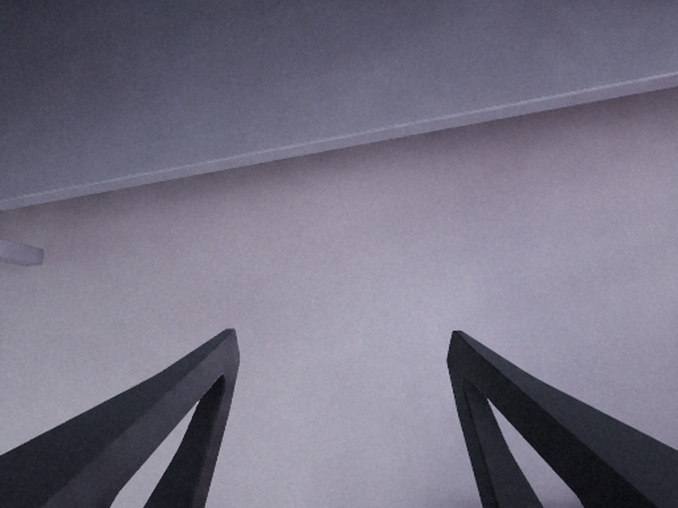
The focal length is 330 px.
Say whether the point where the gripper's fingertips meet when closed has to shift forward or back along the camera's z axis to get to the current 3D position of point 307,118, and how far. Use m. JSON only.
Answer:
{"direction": "forward", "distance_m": 0.365}

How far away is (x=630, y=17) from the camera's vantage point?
438 millimetres

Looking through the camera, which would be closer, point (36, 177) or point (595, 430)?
point (595, 430)

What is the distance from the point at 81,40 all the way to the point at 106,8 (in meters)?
0.07

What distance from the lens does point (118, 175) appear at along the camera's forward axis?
0.51 metres

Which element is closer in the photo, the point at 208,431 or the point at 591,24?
the point at 208,431

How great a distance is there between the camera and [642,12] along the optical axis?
437mm

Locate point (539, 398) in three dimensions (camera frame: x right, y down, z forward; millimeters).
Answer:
(41, 29, 68)

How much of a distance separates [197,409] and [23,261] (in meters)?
0.87

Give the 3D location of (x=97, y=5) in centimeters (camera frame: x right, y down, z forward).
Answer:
(-43.8, -45.0, 60.6)

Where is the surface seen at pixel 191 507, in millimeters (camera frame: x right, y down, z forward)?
(-36, 62, 82)

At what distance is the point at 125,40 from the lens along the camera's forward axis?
57.4 cm

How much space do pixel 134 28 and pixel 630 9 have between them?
0.76 metres

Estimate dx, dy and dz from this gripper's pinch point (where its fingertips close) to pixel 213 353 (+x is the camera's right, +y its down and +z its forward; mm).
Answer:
(-36, -3, -22)

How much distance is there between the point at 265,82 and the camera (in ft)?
1.66

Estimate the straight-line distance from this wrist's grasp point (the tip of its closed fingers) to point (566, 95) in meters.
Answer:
0.49

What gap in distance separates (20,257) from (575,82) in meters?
1.03

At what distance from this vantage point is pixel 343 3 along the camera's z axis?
0.52 metres

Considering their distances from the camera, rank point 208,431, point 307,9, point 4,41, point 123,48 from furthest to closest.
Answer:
point 4,41 > point 123,48 > point 307,9 > point 208,431

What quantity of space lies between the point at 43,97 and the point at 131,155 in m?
0.23

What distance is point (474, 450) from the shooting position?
0.306 feet

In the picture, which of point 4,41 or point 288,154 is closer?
point 288,154

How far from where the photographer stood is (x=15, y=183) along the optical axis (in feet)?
1.76

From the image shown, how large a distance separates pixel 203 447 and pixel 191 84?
578mm

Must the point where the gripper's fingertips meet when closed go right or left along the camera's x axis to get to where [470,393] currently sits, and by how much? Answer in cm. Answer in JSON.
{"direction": "right", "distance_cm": 3.8}

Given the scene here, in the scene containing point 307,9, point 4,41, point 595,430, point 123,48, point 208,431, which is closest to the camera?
point 595,430

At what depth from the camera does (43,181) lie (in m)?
0.53
